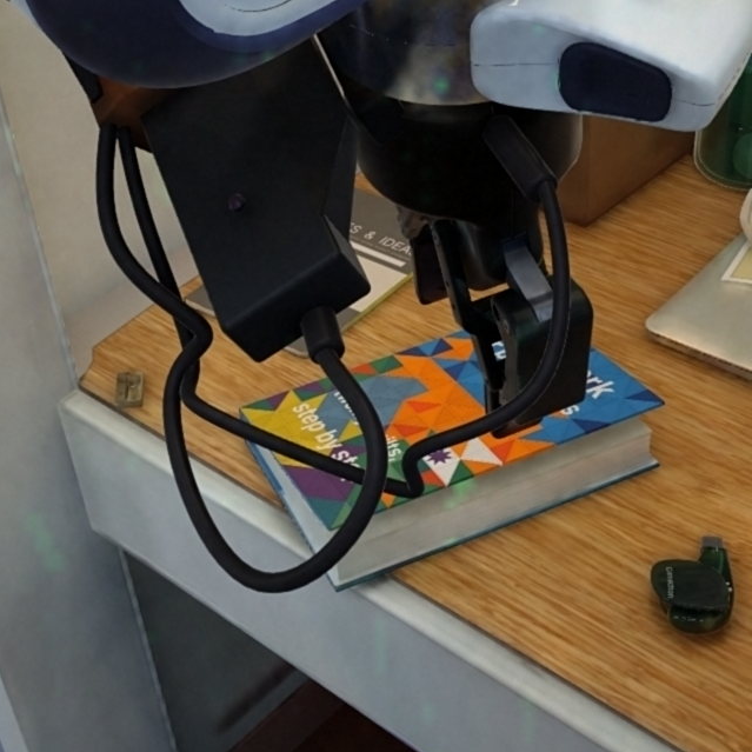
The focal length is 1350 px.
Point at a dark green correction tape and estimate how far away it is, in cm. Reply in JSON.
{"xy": [692, 606], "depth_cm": 76.3}
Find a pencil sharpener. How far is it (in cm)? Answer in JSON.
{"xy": [125, 398], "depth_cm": 99.4}
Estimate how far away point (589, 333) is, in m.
0.438
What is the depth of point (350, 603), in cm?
86.1
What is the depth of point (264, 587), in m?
0.356
